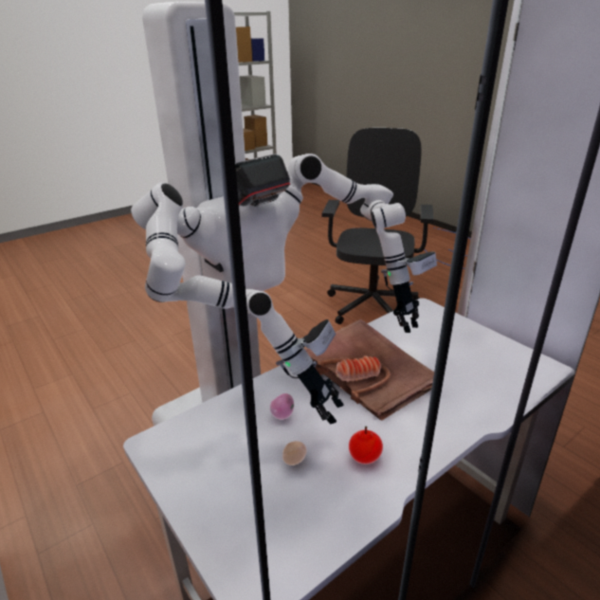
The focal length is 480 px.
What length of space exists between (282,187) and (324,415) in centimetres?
58.0

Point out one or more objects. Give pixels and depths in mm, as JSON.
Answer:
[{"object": "orange ridged cylinder", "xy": [355, 372], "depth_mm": 1382}, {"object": "pink fruit", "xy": [277, 406], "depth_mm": 1271}, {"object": "round red fruit", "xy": [362, 446], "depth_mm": 1132}]

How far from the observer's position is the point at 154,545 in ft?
5.849

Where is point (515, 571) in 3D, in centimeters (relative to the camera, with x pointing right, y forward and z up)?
(75.4, 167.4, -95.0)

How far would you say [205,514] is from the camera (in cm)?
105.4

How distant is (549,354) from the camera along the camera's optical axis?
155.0 cm

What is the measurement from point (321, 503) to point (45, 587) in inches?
48.11

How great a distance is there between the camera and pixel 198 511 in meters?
1.061

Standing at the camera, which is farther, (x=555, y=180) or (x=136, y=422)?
(x=136, y=422)

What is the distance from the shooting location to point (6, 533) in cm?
183.8

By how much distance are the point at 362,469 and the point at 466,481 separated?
107.7 cm

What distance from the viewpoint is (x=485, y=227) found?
1.577m

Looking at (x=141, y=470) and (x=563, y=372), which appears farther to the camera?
(x=563, y=372)

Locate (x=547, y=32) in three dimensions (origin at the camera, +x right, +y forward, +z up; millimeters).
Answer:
(643, 1246, 695)

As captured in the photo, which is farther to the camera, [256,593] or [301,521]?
[301,521]

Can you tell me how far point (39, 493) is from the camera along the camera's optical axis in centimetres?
199.4

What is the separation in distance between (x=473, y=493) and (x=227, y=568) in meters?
1.340

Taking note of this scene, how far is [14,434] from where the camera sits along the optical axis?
2.289 m
